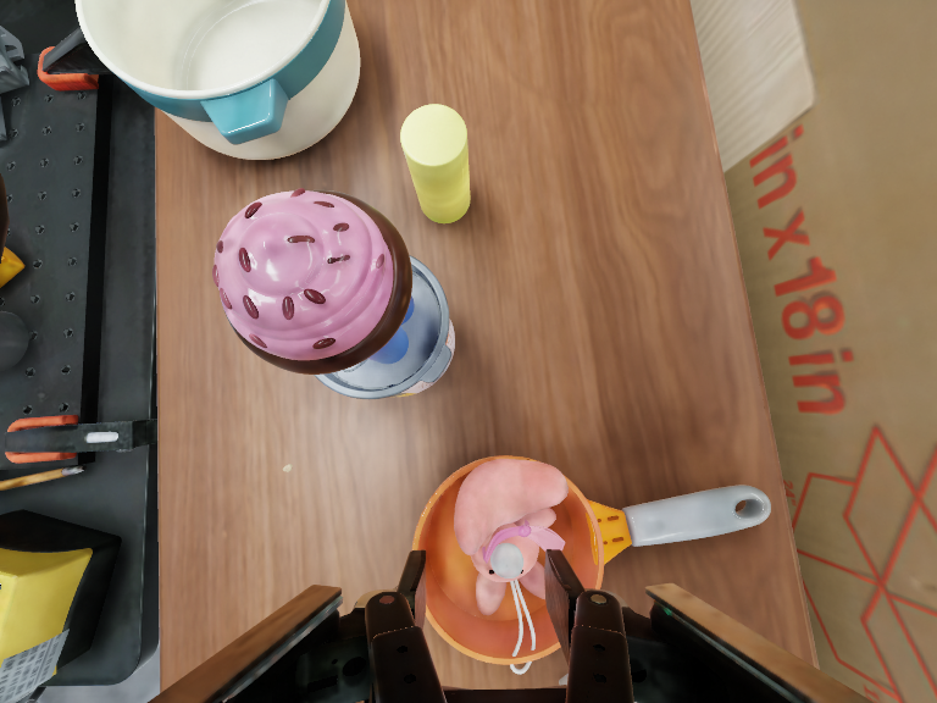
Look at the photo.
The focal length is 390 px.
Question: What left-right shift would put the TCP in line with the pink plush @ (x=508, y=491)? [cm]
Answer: right by 1.0

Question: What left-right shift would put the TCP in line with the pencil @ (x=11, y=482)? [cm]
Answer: left by 31.4

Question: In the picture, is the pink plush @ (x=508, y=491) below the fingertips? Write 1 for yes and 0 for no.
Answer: 0

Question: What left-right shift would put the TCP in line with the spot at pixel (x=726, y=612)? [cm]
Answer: right by 12.7

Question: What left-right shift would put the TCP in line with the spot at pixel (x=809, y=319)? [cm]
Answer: right by 18.2

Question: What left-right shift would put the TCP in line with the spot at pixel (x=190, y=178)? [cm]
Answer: left by 17.7

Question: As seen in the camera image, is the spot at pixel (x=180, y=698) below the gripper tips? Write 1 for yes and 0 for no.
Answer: 1

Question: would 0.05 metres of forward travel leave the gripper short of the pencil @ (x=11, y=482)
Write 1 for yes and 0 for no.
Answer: 1

